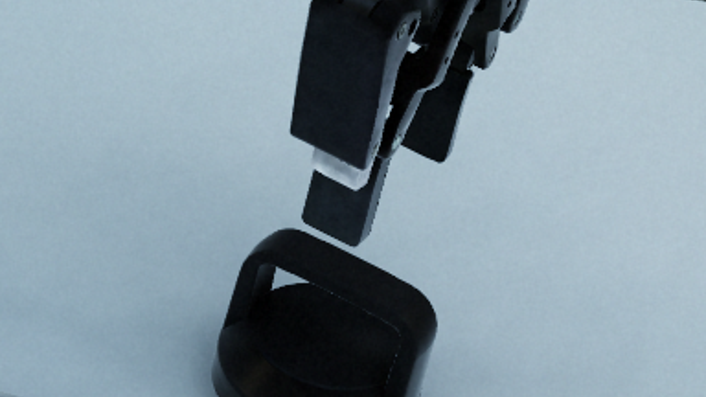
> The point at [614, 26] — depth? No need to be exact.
1.09 metres.
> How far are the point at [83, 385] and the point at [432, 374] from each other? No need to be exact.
0.13 metres.
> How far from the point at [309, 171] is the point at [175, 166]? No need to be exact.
0.06 metres.
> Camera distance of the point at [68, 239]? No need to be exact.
0.87 metres.
